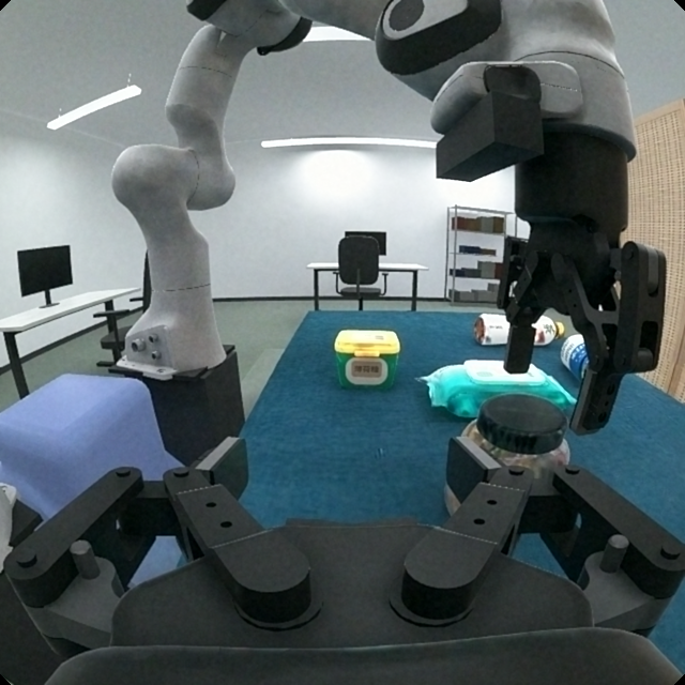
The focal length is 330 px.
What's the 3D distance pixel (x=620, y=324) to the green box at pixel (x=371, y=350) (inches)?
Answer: ~13.4 inches
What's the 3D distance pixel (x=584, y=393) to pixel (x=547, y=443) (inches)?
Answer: ~2.0 inches
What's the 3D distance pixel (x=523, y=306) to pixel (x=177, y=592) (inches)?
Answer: ~9.4 inches
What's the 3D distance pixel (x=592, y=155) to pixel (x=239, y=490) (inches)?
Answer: ~8.9 inches
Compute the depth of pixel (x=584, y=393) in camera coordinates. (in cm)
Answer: ~13.7 centimeters
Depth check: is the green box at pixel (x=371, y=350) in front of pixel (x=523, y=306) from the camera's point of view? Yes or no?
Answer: No
